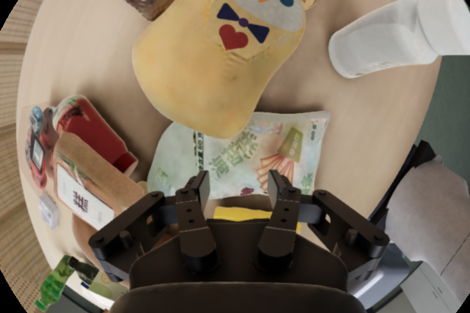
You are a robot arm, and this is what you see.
Measure the gap from the fingertips to the small box @ (46, 209). I need it in inches.
=> 16.2
Say how far the tool tip is from point (390, 269). I need it in inches.
=> 17.6
Homework: given the wrist camera view, must the robot's hand move up or down to point directly at point (92, 275)?
=> down
The gripper tips — how far from point (144, 165), in inches?
=> 5.0
Must the end effector translate rightward to align with point (92, 275)?
=> no
Is point (92, 275) still farther away than 1.7in along the line the tool tip is pointing?
=> no
